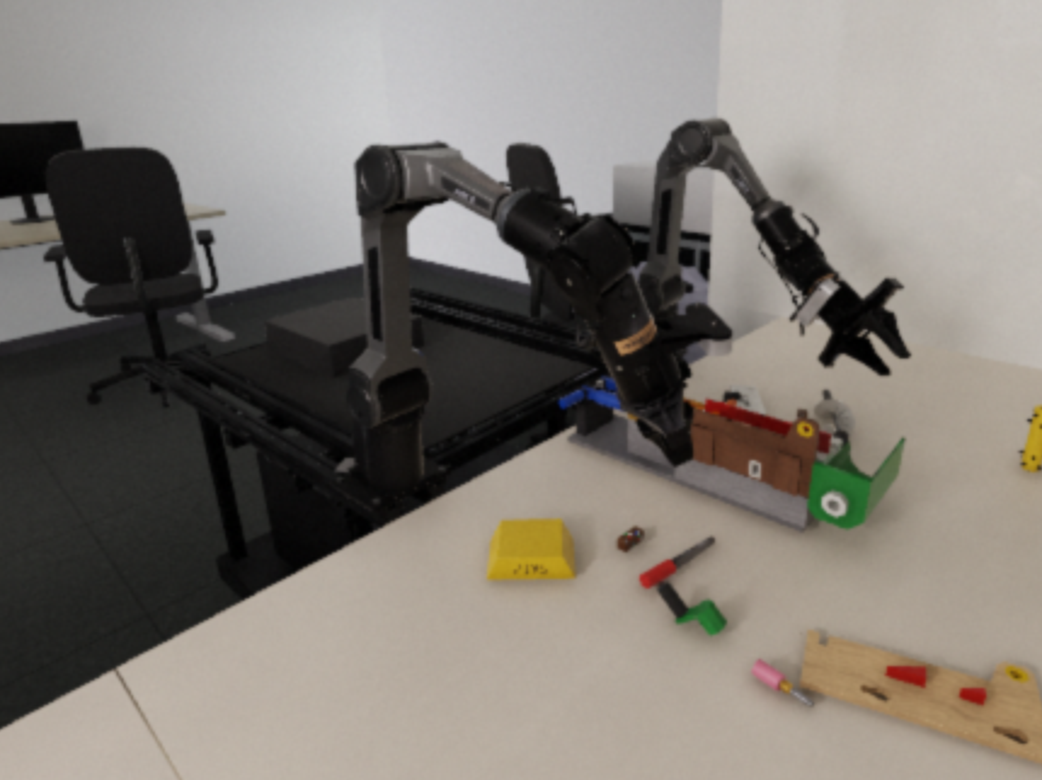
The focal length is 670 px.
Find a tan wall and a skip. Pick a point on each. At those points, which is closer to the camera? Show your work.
Tan wall: pixel (854, 684), depth ≈ 59.3 cm
Skip: pixel (514, 538), depth ≈ 76.8 cm
Compare the depths: 59.3 < 76.8
Answer: tan wall
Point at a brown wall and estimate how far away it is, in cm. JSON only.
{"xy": [728, 454], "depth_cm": 84.7}
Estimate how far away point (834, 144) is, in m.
1.389
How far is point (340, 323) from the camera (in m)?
1.416
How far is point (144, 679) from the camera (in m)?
0.632
